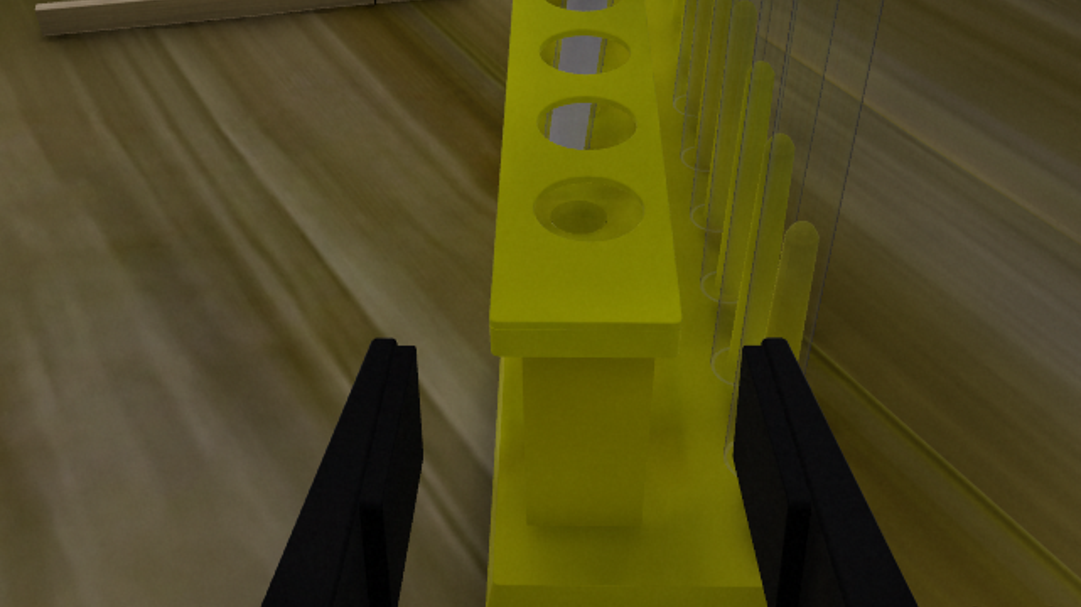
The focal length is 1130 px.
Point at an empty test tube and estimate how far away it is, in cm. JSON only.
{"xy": [847, 39], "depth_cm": 19.1}
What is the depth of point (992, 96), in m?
0.427
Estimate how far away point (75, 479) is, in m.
0.286
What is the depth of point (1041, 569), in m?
0.266
